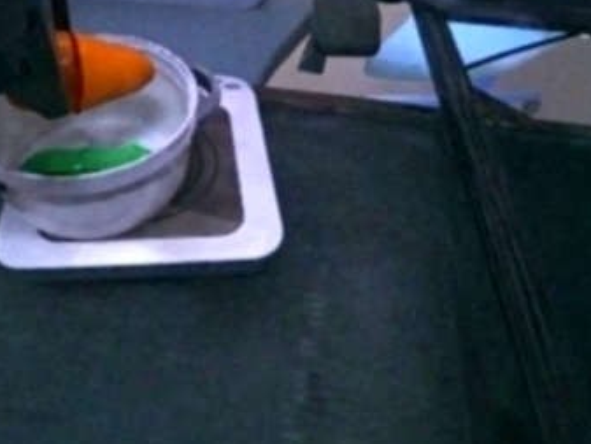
Please give distance of the spot at 27,236 from the spot at 532,374.
[A] 27 cm [B] 16 cm [C] 10 cm [D] 43 cm
A
If I'm looking through this camera, how far away is the spot at 27,236?
[A] 39 cm [B] 117 cm [C] 22 cm [D] 68 cm
C
Find which of the spot at 532,374 and the spot at 342,209 lies farther from the camera.
[A] the spot at 532,374 [B] the spot at 342,209
B
Please compare the spot at 486,204 and the spot at 335,427 and say which is nearer to the camera.
[A] the spot at 335,427 [B] the spot at 486,204
A
I want to know how far the spot at 277,436 is from the camera.
[A] 23 cm [B] 12 cm
A
How far from the camera would you say the spot at 507,195 is?
[A] 32 cm [B] 9 cm [C] 17 cm
A
